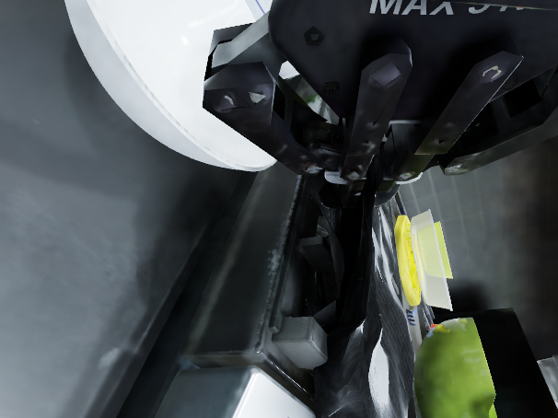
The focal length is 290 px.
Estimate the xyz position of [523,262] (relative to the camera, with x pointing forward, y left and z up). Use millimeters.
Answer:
(804, -720, -157)

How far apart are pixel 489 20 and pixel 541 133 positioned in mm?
54

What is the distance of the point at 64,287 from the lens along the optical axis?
5.78 inches

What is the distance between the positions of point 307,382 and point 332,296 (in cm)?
9.9

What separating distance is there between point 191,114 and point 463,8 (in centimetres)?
21.3

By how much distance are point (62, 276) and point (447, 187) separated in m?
0.767

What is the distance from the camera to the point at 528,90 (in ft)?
0.326

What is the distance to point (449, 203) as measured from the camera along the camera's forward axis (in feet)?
2.374

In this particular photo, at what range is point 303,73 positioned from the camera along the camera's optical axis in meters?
0.079

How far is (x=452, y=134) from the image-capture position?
0.089 meters

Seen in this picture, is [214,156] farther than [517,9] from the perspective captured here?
Yes

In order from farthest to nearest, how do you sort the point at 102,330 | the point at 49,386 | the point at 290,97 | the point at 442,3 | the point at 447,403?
the point at 447,403
the point at 102,330
the point at 49,386
the point at 290,97
the point at 442,3

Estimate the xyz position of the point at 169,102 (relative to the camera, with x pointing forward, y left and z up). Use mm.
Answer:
(226, 84, 83)

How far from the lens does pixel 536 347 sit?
1070 millimetres

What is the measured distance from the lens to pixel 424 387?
0.349 m

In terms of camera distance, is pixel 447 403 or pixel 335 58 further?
pixel 447 403

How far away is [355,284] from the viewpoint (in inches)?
5.74

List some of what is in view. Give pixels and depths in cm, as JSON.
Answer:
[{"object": "plastic container", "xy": [424, 255], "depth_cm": 45.8}, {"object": "stove grate", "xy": [301, 261], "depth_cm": 19.3}]
